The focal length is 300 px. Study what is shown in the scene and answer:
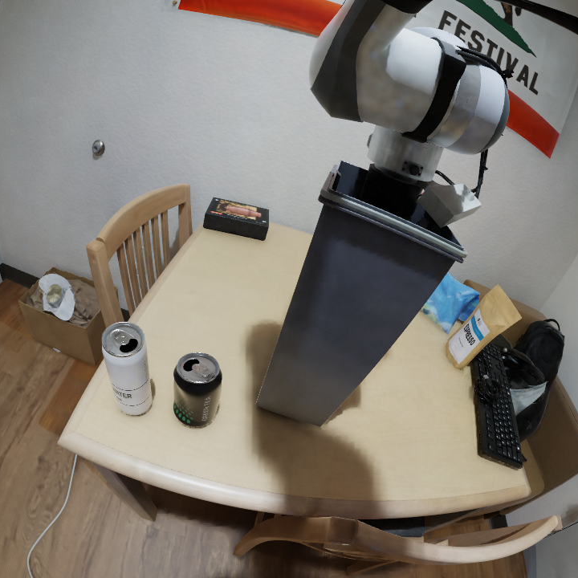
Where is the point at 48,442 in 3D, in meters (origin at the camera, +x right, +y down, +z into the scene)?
(-0.959, 0.610, 0.802)

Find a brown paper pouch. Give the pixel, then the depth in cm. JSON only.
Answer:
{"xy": [480, 325], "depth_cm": 62.9}

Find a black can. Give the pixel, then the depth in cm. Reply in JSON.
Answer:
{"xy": [193, 412], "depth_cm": 36.5}

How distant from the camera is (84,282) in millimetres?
1248

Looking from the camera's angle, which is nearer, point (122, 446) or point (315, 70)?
point (315, 70)

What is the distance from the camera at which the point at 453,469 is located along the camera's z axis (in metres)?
0.429

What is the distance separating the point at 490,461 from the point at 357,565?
70.5 cm

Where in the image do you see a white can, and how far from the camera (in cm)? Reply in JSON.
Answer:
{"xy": [124, 375], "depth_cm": 30.7}

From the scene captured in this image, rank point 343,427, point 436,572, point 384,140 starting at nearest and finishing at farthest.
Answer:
1. point 384,140
2. point 343,427
3. point 436,572

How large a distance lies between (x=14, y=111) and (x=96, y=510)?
168.9cm

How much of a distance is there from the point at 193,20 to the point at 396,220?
0.993 m

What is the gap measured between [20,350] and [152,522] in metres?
1.037

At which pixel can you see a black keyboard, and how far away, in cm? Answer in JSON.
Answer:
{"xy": [506, 442], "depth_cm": 47.2}

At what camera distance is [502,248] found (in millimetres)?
1040

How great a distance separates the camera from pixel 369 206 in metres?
0.244

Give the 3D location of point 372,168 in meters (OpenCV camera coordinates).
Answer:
(0.101, -0.146, 0.331)

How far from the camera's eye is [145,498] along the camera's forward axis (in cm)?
60.3

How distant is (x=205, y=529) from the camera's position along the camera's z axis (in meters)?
0.793

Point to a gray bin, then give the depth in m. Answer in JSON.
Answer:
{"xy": [368, 292], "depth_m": 0.293}

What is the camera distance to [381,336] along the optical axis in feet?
1.051

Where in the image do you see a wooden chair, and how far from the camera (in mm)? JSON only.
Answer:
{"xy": [324, 537], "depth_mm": 245}

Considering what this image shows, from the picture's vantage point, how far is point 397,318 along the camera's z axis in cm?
30.2

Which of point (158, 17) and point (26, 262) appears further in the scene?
point (26, 262)
